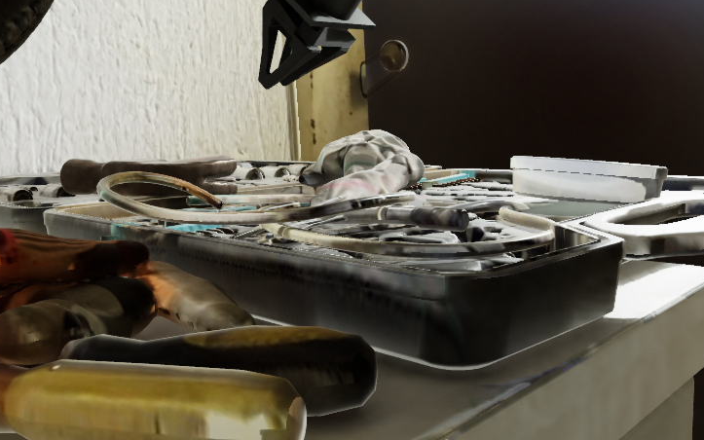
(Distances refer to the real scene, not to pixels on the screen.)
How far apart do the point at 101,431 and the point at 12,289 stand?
0.384ft

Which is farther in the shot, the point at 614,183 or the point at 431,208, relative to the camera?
the point at 614,183

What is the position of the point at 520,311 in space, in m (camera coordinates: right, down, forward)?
(0.060, 0.033, 0.269)

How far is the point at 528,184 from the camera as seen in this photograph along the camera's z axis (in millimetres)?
502

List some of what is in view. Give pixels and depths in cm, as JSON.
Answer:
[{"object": "silver socket", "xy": [7, 195], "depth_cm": 62.2}, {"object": "round grey disc", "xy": [538, 183], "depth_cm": 49.4}, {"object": "cream tube", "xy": [355, 242], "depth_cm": 34.3}]

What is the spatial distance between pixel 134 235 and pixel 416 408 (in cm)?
21.4

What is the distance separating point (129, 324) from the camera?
1.004 feet

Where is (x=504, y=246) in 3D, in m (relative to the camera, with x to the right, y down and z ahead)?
(0.071, 0.012, 0.347)

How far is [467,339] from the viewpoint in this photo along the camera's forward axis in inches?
10.20

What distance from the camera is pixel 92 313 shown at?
284 millimetres

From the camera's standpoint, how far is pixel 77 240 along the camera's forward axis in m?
0.323

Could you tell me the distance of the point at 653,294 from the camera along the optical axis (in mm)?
382

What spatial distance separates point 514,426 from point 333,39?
516 millimetres

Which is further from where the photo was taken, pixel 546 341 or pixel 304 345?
pixel 546 341

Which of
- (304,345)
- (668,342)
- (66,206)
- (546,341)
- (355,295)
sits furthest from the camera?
(66,206)

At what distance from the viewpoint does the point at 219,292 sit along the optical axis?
326 mm

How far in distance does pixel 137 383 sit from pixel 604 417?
0.200 metres

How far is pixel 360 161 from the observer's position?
558 millimetres
